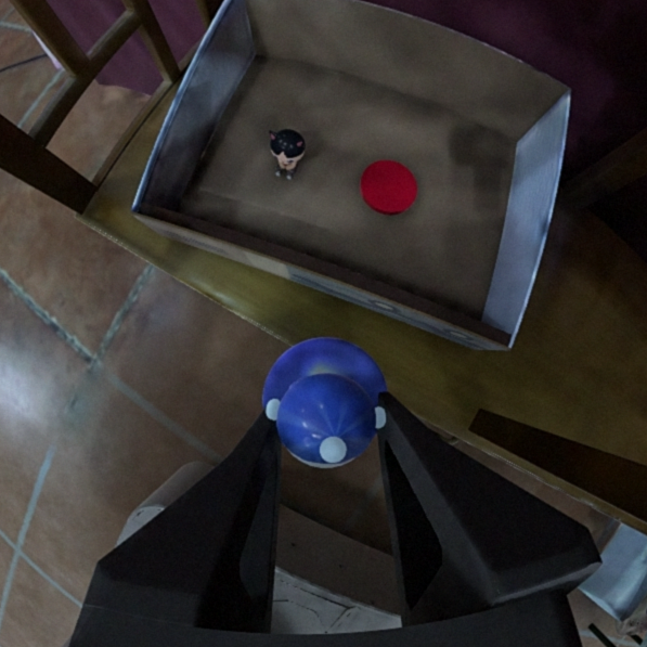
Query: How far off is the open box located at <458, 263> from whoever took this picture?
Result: 279 mm
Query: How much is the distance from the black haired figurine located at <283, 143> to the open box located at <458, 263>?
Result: 160 mm
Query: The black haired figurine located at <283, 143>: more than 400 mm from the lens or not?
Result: no
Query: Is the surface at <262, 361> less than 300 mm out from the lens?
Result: no
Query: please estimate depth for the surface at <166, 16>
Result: 334 mm
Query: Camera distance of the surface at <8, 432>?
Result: 606 mm
